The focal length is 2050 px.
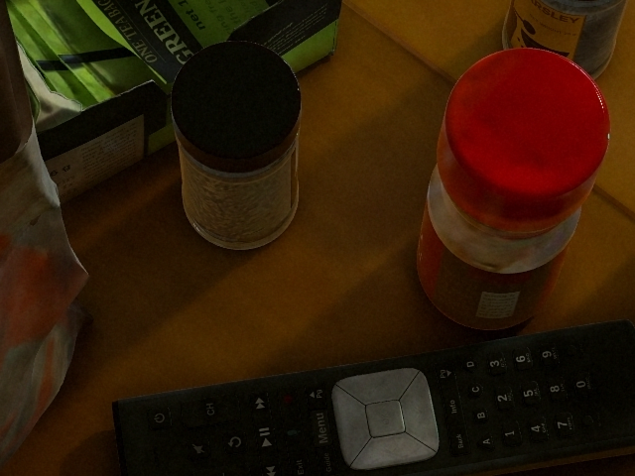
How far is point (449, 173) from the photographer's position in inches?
25.93

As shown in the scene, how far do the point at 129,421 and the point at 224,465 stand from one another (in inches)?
1.48

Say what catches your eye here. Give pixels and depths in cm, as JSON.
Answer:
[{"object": "red capped bottle", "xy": [485, 279], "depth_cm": 71.1}]

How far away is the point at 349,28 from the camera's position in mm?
808

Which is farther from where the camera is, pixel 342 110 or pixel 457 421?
pixel 342 110

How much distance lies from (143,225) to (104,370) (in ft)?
0.193

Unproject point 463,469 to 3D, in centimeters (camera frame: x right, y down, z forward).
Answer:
(5.2, 8.2, 72.0)

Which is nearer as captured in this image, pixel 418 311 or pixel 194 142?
pixel 194 142

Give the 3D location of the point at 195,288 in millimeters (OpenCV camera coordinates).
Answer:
(-46, 19, 768)

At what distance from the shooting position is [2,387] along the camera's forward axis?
0.631 m

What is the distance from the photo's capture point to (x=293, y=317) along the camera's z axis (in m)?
0.764

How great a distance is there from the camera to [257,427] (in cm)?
72.1

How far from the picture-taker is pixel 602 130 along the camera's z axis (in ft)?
2.123

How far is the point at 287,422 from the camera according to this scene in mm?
721

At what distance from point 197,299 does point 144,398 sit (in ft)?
0.174

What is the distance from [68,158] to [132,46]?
0.050m

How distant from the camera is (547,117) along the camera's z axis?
648 mm

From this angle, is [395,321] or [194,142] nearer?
[194,142]
